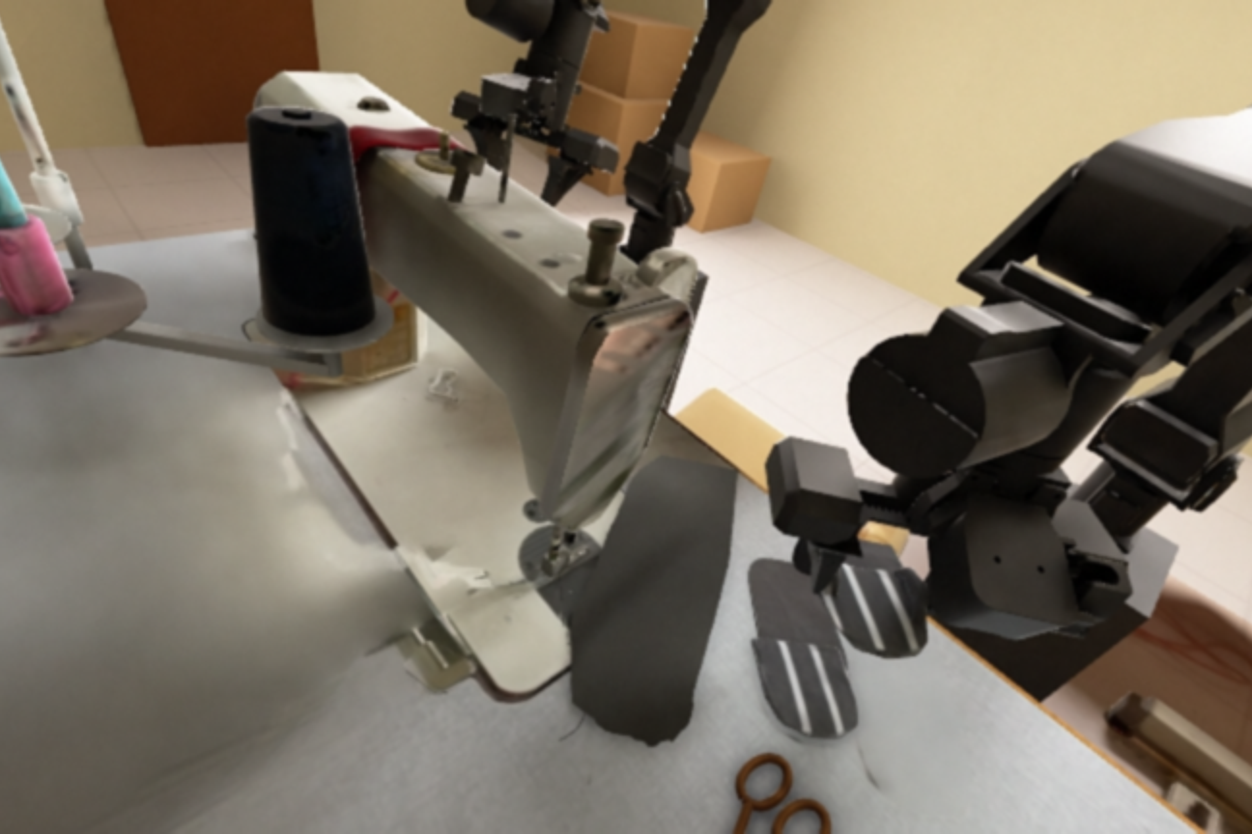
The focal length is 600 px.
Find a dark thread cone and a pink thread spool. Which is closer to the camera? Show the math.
Dark thread cone: pixel (313, 168), depth ≈ 33.6 cm
Pink thread spool: pixel (35, 288), depth ≈ 40.7 cm
Depths: 33.6 < 40.7
Answer: dark thread cone
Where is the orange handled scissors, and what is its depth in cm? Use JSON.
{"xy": [750, 802], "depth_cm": 34.5}
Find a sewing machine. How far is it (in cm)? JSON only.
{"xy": [611, 329], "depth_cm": 29.0}
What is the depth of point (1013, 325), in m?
0.22
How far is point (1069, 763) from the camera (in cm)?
40.0
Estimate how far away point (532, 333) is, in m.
0.33
